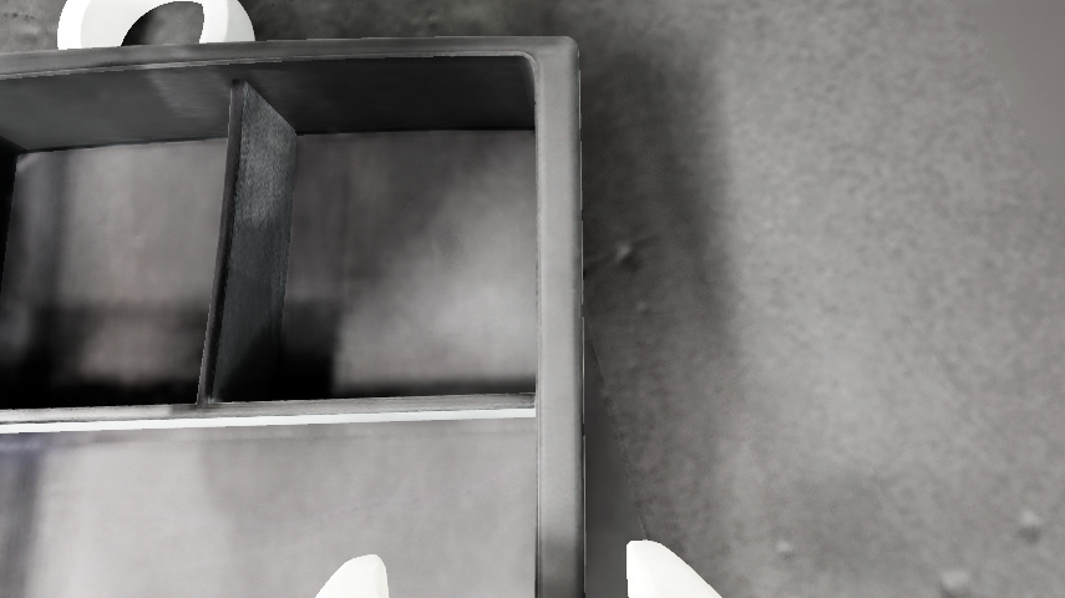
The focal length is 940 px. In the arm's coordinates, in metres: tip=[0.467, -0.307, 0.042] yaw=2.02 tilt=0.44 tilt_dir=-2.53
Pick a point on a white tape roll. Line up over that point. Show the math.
White tape roll: at (108, 16)
Spot straight below the gripper: (548, 554)
Error right in the image ≈ -0.127 m
Error up in the image ≈ 0.139 m
Image right, in the arm's axes = (cos(yaw), sin(yaw)) = (cos(2.02), sin(2.02)) = (-0.434, 0.901)
Image up, in the arm's axes = (-sin(yaw), cos(yaw)) = (-0.901, -0.434)
Move = error right * image right + error up * image up = -0.127 * (-0.434, 0.901) + 0.139 * (-0.901, -0.434) = (-0.070, -0.175) m
New position = tip + move = (0.467, -0.307) + (-0.070, -0.175) = (0.397, -0.482) m
Distance to move = sqrt((-0.070)^2 + (-0.175)^2) = 0.188 m
Lined up before the move (within 0.02 m)? 0.188 >= 0.02, so no
